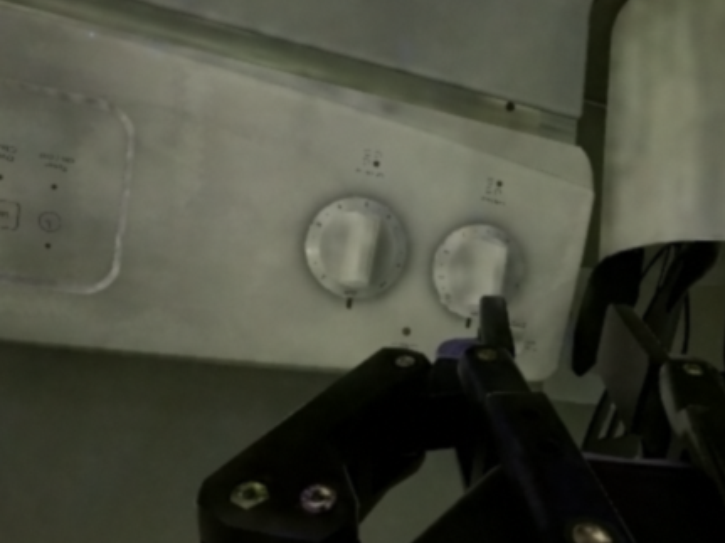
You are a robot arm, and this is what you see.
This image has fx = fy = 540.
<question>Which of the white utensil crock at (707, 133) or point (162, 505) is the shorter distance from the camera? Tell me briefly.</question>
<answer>The white utensil crock at (707, 133) sits closer.</answer>
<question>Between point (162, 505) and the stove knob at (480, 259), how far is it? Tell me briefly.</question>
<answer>Somewhere around 26.0 centimetres.</answer>
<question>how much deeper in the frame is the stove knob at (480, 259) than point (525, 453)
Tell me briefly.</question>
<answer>It's 21.8 centimetres deeper.</answer>
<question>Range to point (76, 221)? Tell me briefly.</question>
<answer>Depth: 28.8 centimetres.</answer>
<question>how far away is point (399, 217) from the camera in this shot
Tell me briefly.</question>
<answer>The depth is 31.1 centimetres.</answer>
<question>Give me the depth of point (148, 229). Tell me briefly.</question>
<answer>Approximately 29.1 centimetres.</answer>
